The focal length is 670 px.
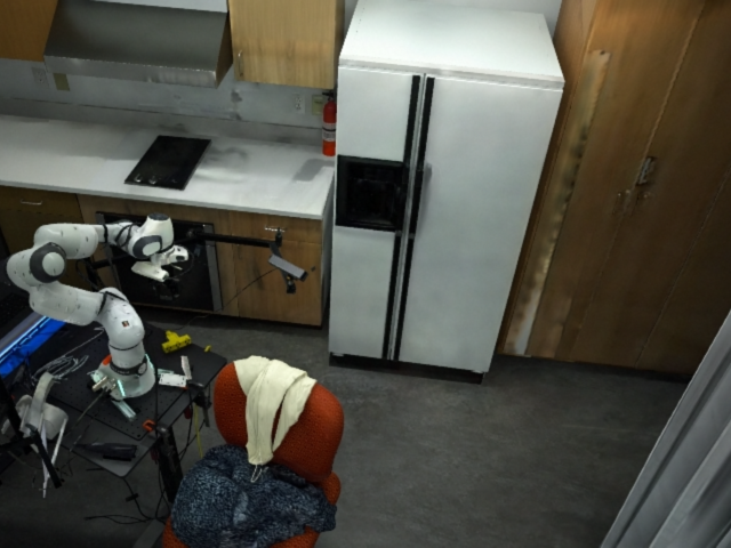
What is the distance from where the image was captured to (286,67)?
9.734ft

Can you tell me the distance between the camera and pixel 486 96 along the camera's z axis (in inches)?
98.40

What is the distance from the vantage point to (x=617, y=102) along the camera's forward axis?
263.1cm

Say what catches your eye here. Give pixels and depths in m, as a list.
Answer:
- white cloth [271, 389]: 2.259 m
- dark blue jacket [208, 500]: 2.245 m
- refrigerator door [500, 171]: 2.695 m
- kitchen drawer [254, 227]: 3.237 m
- freezer door [370, 166]: 2.741 m
- dark grey tapered cylinder [119, 452]: 2.215 m

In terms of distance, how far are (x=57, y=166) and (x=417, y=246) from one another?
1.85 meters

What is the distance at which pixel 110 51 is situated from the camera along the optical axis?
2797mm

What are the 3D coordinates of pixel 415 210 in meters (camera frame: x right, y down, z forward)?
(0.208, -0.266, 2.799)

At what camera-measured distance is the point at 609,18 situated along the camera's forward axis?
2.43 m

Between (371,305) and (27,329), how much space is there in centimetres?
150.2

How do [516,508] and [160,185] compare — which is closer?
[516,508]

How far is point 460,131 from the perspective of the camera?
2.60m

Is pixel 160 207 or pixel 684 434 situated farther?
pixel 160 207

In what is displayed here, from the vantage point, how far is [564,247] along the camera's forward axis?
3111 mm

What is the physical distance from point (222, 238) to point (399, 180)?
770 millimetres

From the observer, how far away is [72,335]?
8.629 ft

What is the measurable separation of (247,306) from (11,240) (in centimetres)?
126.8

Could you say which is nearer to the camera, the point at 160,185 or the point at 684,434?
the point at 684,434

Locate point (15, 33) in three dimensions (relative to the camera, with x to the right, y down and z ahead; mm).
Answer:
(-1583, -1087, 2995)
